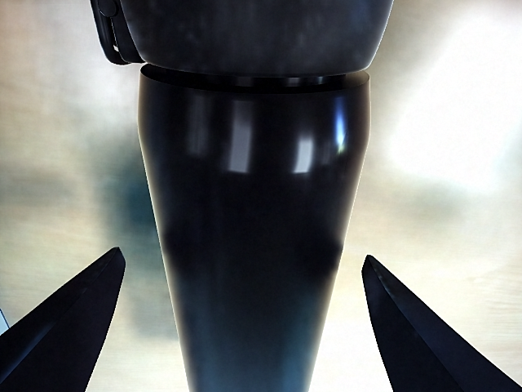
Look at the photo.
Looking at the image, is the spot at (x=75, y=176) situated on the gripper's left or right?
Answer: left
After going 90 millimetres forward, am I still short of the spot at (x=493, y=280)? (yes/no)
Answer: No
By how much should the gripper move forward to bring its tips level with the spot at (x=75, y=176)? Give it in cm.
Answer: 3.5
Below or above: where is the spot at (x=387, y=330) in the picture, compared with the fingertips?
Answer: Below
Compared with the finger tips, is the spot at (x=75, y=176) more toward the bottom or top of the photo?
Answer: Top
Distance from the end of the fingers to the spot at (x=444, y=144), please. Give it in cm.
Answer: 10.4
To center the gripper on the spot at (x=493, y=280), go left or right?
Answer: right
